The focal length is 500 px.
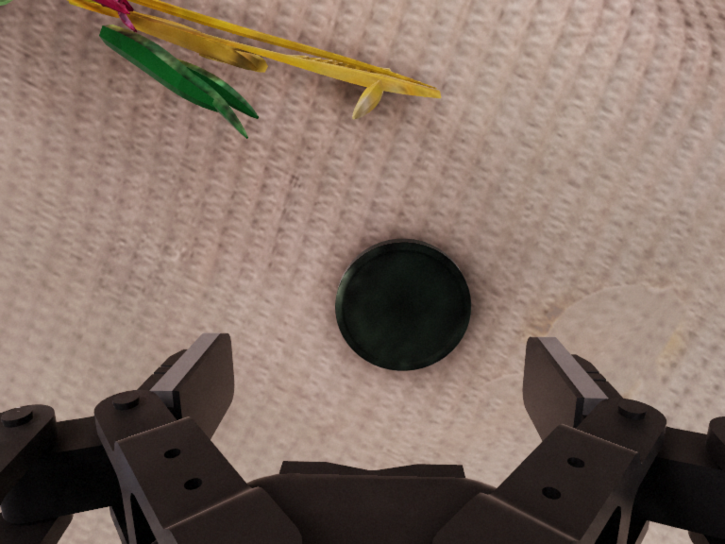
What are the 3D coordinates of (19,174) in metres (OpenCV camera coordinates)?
(-0.147, -0.042, 0.214)

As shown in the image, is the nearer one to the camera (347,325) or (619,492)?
(619,492)

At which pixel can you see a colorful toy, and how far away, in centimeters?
(346, 70), 16.7 centimeters

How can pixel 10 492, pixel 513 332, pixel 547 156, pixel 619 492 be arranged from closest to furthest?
pixel 619 492
pixel 10 492
pixel 547 156
pixel 513 332

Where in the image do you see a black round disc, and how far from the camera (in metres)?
(400, 322), 0.215 metres

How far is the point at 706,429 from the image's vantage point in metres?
0.233

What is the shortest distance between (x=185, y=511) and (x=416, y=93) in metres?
0.148

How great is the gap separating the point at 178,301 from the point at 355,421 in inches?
3.93

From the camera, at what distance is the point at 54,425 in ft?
0.320

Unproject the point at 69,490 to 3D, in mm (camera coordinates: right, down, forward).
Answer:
(-57, 42, 97)

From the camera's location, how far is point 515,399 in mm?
233

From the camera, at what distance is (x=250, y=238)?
0.713 feet

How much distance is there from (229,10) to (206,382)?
0.146 m

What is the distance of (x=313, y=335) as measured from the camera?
22.8 centimetres

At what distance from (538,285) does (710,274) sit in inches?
2.85

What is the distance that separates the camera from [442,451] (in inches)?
9.52

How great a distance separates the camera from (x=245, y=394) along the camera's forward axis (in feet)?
0.780

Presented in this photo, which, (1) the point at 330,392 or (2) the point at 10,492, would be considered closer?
(2) the point at 10,492

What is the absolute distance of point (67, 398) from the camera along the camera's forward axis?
0.242 m
